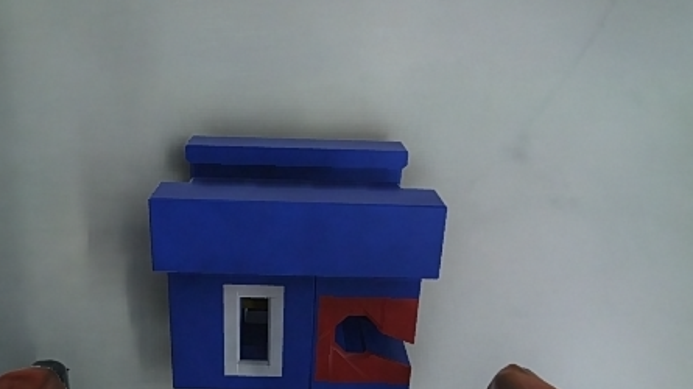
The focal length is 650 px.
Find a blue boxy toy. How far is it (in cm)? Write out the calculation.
Location: (334, 241)
Edges: (152, 261), (438, 269)
Size in pixels = sqrt((438 - 152)^2 + (269 - 261)^2) = 286 px
Physical size: about 5.0 cm
Depth = focal length * physical size / size in pixels = 650 * 5.0 / 286 = 11.4 cm
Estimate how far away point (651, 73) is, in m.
0.16
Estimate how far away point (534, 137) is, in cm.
16.0
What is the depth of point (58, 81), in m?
0.16
